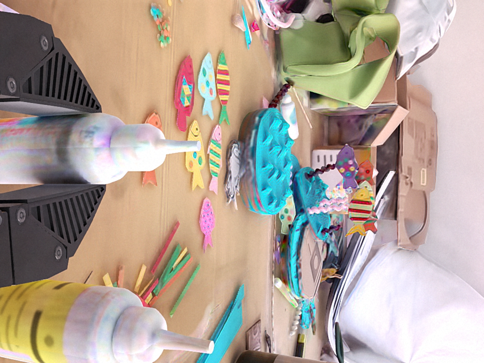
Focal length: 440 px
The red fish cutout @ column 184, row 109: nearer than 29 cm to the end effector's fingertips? Yes.
